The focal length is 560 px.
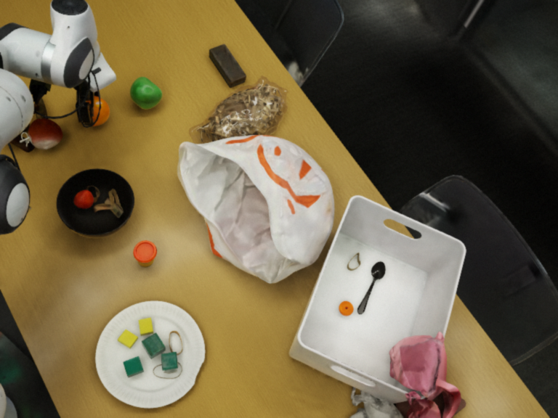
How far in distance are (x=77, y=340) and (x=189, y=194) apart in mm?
399

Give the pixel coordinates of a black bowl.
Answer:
(96, 221)

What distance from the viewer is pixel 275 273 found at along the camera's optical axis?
1.29 m

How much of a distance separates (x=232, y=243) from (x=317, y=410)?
1.365 ft

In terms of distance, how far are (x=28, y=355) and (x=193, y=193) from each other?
20.24 inches

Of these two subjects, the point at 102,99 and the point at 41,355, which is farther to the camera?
the point at 102,99

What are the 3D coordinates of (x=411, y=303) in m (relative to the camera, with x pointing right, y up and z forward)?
(0.322, -0.230, 1.355)

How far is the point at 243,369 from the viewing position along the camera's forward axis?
122.5 cm

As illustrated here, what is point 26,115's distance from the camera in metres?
0.93

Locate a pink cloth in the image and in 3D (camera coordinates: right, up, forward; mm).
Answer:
[422, 356], at (292, -301, 1135)

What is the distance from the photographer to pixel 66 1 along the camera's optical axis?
1.11 m

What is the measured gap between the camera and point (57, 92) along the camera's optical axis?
1465mm

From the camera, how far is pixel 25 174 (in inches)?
53.08

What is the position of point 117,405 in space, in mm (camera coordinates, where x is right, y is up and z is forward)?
(-334, -406, 1153)

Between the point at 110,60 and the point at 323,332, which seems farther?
the point at 110,60

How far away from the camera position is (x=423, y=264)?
54.09 inches

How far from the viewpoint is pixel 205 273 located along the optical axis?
51.55 inches

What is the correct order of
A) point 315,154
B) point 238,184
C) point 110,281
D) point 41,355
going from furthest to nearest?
point 315,154 → point 238,184 → point 110,281 → point 41,355

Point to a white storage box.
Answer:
(410, 267)

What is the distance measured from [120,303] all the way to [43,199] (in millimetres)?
320
